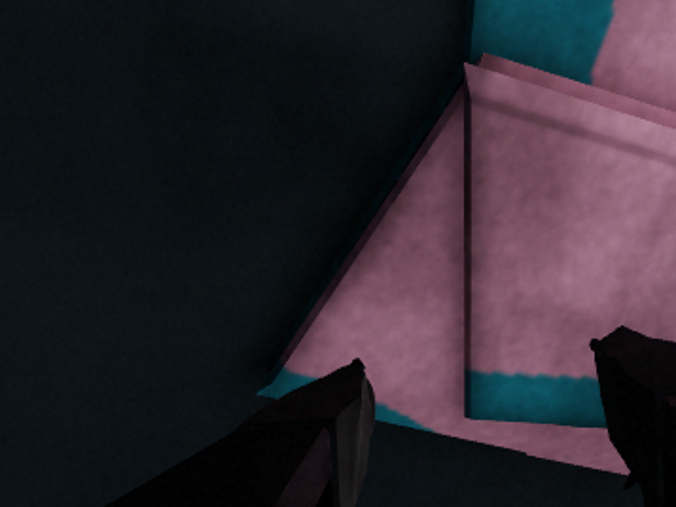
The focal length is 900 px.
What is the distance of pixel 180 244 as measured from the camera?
0.640 ft

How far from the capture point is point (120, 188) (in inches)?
7.43

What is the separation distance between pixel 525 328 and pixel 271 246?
2.20 inches

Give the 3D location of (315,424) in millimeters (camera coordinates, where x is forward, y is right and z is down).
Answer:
(123, -3, 22)

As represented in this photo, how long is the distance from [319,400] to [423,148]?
5.9cm

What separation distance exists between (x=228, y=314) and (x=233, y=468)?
0.10m

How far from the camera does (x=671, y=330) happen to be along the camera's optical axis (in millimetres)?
183

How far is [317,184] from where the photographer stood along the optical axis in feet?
0.61

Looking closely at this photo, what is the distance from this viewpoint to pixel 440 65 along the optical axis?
17.0 centimetres

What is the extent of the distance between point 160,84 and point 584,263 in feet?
0.29

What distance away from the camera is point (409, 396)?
0.20 m

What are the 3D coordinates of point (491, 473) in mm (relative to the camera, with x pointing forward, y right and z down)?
(225, 38, 54)

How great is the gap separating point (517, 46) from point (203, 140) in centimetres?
6.5

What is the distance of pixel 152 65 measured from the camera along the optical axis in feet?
0.57

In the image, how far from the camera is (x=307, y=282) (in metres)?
0.20

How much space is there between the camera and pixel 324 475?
0.402 ft

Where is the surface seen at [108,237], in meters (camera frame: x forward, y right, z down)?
(0.195, -0.046, -0.004)
